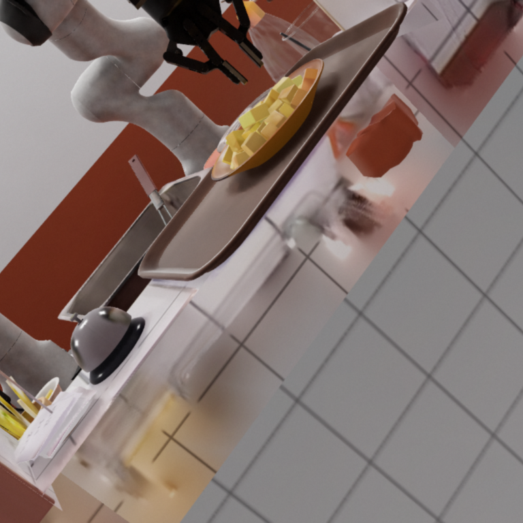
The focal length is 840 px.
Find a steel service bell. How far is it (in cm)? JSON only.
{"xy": [96, 356], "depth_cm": 91.4}
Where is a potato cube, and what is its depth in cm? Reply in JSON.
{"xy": [253, 118], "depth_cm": 97.9}
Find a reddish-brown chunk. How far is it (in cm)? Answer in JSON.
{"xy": [385, 147], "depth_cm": 115.9}
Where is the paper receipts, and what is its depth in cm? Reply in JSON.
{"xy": [59, 423], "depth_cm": 87.3}
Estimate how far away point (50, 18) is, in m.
1.46
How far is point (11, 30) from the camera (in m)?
1.46
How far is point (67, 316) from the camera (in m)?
1.44
